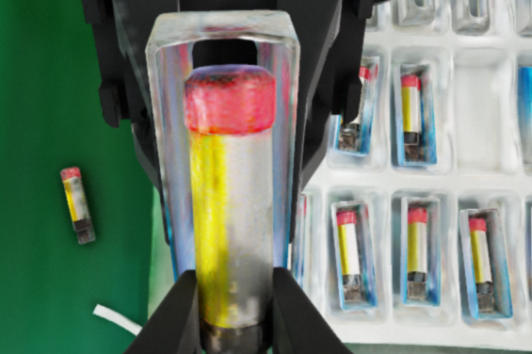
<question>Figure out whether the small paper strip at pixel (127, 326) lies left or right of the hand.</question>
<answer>Left</answer>
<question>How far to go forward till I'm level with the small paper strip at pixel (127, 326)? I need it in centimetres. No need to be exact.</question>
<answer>26 centimetres</answer>
